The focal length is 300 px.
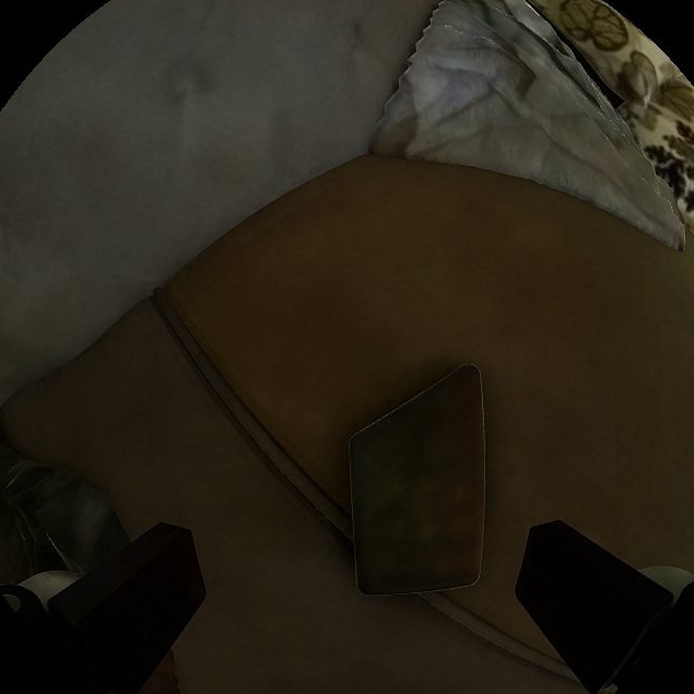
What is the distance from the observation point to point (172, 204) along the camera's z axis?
0.486 ft

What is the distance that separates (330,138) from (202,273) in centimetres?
14.2

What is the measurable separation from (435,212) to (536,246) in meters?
0.071

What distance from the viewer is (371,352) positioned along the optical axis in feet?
0.447

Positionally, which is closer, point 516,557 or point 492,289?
point 516,557

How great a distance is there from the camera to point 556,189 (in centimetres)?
19.4

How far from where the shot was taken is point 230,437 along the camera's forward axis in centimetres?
12.4

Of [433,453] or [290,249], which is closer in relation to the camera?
[433,453]

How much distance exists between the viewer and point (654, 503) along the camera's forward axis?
0.084 meters

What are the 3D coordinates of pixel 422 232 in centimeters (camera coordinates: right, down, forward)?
(4.5, -6.9, 16.4)

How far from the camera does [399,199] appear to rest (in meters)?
0.181

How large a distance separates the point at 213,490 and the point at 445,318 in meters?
0.134

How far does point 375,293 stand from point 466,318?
0.155ft

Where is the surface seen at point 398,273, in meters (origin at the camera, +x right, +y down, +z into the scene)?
(0.027, -0.038, 0.150)

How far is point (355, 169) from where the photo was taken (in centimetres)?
20.6

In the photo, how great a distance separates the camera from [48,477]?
9.1cm

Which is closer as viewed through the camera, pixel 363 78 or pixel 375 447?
pixel 375 447
